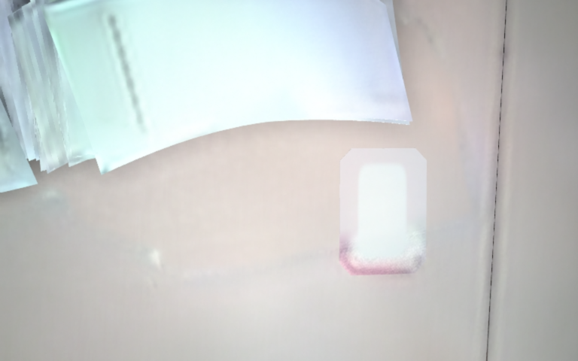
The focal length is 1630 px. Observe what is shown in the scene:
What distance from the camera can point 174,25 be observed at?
1.360ft

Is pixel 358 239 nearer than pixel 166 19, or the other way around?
pixel 166 19

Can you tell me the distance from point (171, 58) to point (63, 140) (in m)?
0.036

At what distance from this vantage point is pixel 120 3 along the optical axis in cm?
41.2

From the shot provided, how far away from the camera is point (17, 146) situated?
43.4 centimetres

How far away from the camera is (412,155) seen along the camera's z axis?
18.79 inches

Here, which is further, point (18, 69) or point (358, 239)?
point (358, 239)

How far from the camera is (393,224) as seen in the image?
477 millimetres

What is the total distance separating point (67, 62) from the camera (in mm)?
416

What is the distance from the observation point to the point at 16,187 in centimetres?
43.4

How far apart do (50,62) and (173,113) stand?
0.035m

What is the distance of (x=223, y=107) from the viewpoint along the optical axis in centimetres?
42.1

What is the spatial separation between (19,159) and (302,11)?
8.5cm

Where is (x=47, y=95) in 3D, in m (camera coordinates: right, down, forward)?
(-0.063, -0.022, 0.423)

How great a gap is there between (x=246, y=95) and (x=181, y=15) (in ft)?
0.089

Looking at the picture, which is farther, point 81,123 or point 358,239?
point 358,239

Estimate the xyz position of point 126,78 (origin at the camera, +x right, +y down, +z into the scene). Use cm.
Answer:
(-4.2, -2.6, 41.5)

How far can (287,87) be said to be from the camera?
42.7 centimetres

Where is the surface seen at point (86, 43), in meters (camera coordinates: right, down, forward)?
(-0.051, -0.035, 0.414)

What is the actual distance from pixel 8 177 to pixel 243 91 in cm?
6.7
